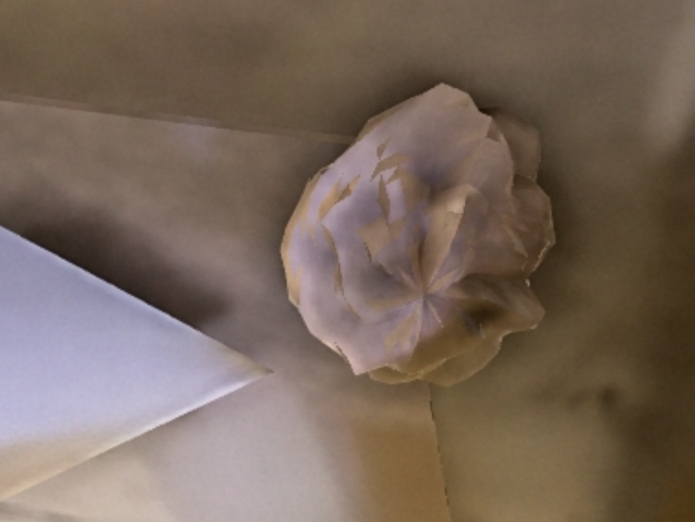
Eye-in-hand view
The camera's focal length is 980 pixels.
Q1. The point at (307, 151) and the point at (591, 342): which of them is farther from the lens?
A1. the point at (591, 342)

Q2. From where this photo was taken, how far away is the white rectangular slab @ (45, 353)?
A2. 18.8 cm

Q3. Checking: how far is the point at (339, 151) from my camera right now?
A3. 18.4 cm

Q4. depth of the point at (170, 83)
A4. 18.0 cm

Q5. How far is the point at (622, 13) from me, looking through this camera?
A5. 17.0 cm

